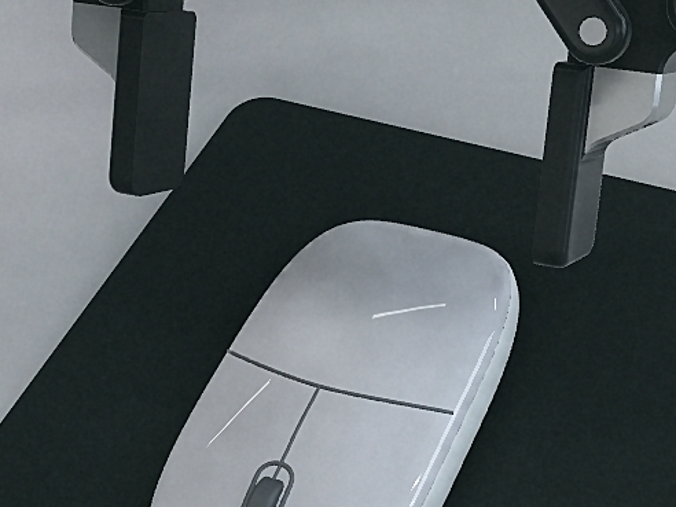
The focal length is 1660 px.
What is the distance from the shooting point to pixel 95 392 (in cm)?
39.5

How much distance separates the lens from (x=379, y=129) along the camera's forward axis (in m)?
0.44

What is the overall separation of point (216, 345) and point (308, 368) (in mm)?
45

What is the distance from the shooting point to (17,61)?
0.48 metres

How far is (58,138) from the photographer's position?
1.510 feet

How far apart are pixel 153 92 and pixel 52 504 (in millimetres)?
99

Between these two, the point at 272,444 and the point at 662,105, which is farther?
the point at 272,444

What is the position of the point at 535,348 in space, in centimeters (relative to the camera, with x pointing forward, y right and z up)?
(38.3, 4.6, -2.2)

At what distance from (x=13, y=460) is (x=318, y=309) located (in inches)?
3.14

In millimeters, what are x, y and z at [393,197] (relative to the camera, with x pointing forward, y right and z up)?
(422, 14, 14)

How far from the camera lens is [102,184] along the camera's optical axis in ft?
1.46

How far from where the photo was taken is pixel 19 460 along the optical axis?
1.261 ft

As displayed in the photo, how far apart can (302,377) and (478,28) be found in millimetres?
146

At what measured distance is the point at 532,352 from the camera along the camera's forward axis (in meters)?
0.38

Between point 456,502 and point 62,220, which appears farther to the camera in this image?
point 62,220

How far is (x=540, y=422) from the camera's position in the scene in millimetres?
369

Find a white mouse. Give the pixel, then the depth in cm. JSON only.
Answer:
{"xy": [345, 393], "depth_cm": 35.4}

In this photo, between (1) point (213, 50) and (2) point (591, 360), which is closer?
(2) point (591, 360)
